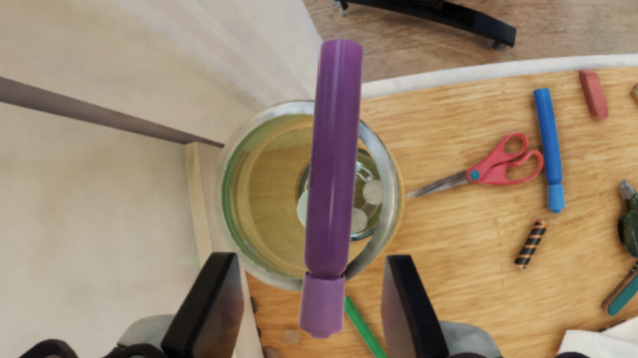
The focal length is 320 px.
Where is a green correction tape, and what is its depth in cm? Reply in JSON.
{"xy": [634, 240], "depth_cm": 21.9}
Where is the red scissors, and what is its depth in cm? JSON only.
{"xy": [496, 174], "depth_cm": 26.7}
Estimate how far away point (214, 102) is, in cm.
15.1
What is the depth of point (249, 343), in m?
0.289
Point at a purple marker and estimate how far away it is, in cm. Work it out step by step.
Pixel: (328, 241)
Edges: (310, 157), (356, 161)
Apparent size = sqrt((356 - 310)^2 + (161 - 157)^2) = 46 px
True size ≈ 1.7 cm
Depth = focal length * true size / apparent size = 320 * 1.7 / 46 = 11.8 cm
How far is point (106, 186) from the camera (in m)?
0.174
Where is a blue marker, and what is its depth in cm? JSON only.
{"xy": [550, 139], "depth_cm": 24.9}
